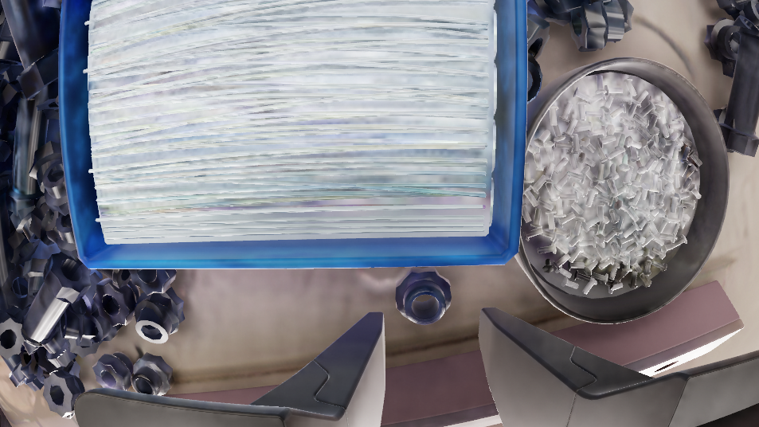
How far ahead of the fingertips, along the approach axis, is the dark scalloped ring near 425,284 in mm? 15 mm forward.
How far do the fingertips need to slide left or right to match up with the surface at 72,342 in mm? 141 mm to the left, roughly.
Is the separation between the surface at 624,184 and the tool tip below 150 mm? Yep.
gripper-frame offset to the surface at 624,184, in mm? It's 67 mm to the right, 38 mm up and 20 mm forward in the gripper's frame.
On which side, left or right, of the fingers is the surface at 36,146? Left, I think.
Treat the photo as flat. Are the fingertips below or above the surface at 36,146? The fingertips appear below the surface at 36,146 in the photo.
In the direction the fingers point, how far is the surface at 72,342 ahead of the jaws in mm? Roughly 8 mm ahead of the tips.
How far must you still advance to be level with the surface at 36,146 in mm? That'd be 9 mm.
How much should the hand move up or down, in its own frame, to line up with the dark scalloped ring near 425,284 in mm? 7 mm up.
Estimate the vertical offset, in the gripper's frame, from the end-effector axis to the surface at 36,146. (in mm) Jog 60 mm up.
